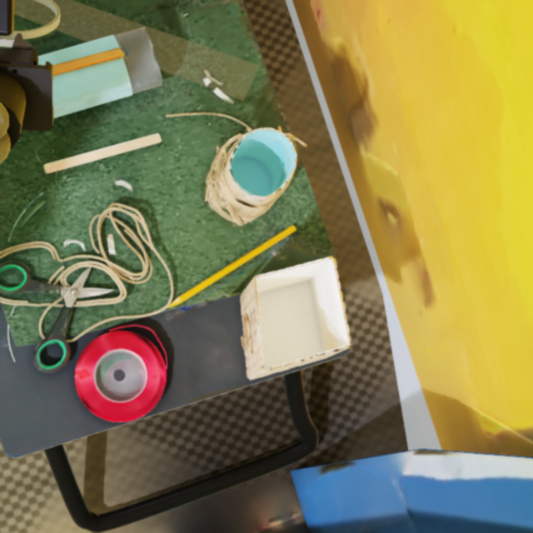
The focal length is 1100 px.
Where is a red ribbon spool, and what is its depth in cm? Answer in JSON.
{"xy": [106, 360], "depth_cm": 116.0}
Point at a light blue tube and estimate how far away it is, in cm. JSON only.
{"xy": [132, 61], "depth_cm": 115.0}
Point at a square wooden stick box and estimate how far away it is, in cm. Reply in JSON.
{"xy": [304, 322], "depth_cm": 119.1}
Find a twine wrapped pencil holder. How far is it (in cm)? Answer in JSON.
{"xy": [260, 183], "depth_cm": 120.7}
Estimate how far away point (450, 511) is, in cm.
116.3
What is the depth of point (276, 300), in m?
1.191
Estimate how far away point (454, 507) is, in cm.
115.7
